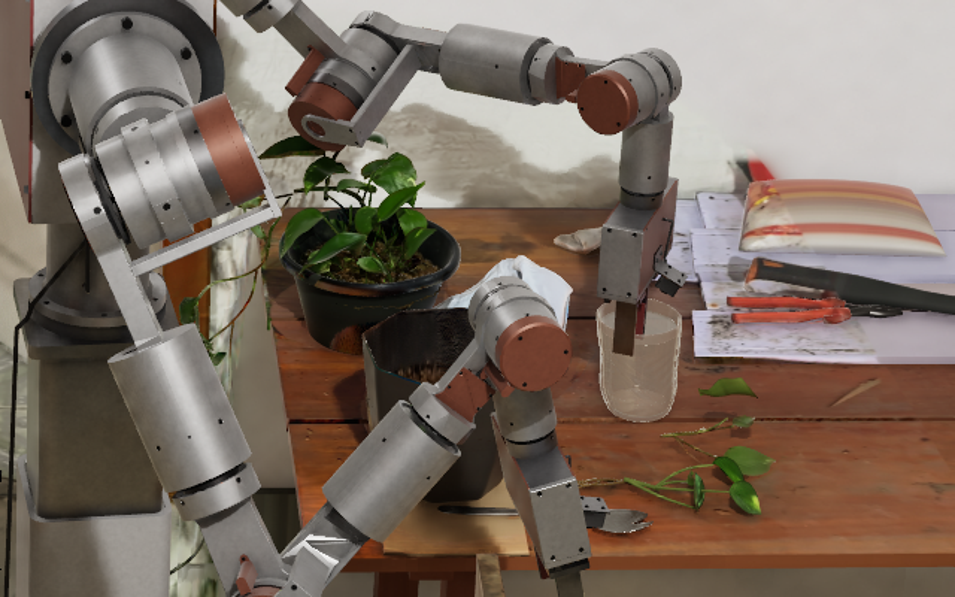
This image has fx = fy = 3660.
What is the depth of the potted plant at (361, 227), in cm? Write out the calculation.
Actual span ≈ 16.5 cm
Edges: (283, 267), (416, 200)
Span in pixels = √((416 - 283)² + (267 - 200)²) = 149 px
Depth = focal length · actual span / span in pixels = 3660 · 16.5 / 149 = 405.3 cm
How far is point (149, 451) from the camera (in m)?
3.131
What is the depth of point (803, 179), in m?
4.441
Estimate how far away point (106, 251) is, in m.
3.095
